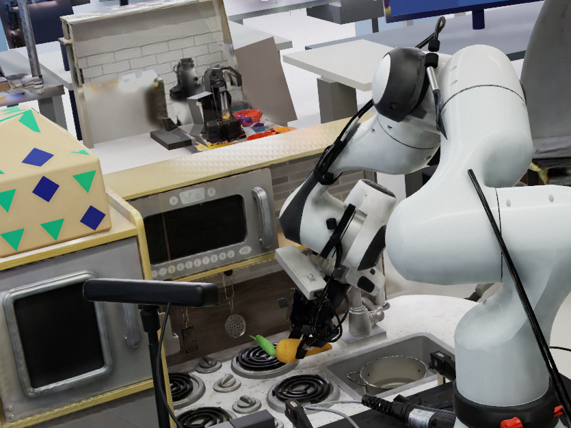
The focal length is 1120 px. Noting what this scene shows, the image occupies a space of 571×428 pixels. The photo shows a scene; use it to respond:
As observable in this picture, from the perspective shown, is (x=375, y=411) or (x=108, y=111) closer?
(x=375, y=411)

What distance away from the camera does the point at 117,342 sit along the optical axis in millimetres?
1733

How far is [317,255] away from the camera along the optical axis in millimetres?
1974

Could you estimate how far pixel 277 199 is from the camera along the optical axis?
2.20 metres

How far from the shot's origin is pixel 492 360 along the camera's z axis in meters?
1.29

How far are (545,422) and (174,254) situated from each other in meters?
0.88

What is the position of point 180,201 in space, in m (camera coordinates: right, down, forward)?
(-0.184, -0.022, 1.967)

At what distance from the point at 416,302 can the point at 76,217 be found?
37.60 inches

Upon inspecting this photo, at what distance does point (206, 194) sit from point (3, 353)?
0.49m

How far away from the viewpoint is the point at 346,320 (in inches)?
92.11

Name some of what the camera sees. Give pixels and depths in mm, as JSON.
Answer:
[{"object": "hanging utensil", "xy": [237, 335], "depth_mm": 2193}, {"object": "carrot plushy", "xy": [287, 347], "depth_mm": 2020}]

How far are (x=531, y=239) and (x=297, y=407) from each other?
1.788ft

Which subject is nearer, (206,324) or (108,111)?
(206,324)

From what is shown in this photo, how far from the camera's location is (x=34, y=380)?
5.534 feet

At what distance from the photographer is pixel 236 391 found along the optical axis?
82.53 inches

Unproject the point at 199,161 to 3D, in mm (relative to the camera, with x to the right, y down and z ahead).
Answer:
(-159, -97, 2066)

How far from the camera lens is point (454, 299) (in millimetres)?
2380
